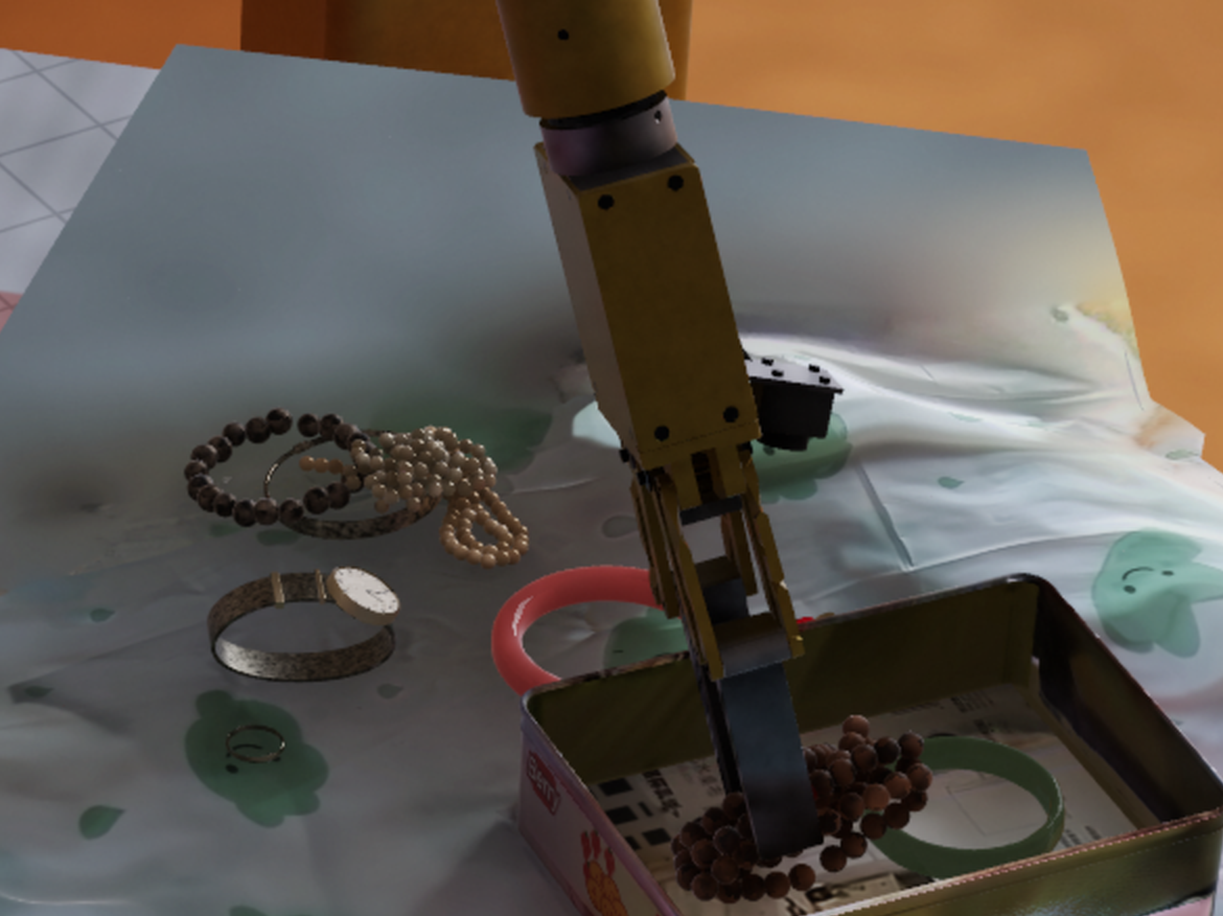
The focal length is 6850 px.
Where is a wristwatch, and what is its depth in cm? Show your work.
Location: (368, 599)
Opposite edges: (207, 632), (394, 620)
Size in pixels = sqrt((394 - 207)^2 + (632 - 620)^2) = 187 px
True size: about 6.4 cm
Depth = focal length * true size / size in pixels = 6850 * 6.4 / 187 = 234.4 cm
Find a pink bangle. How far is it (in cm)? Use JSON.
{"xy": [559, 592], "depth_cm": 240.4}
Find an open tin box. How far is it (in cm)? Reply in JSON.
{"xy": [619, 718], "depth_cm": 232.1}
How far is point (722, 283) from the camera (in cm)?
218.4
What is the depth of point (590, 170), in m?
2.188
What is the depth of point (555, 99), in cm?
217.8
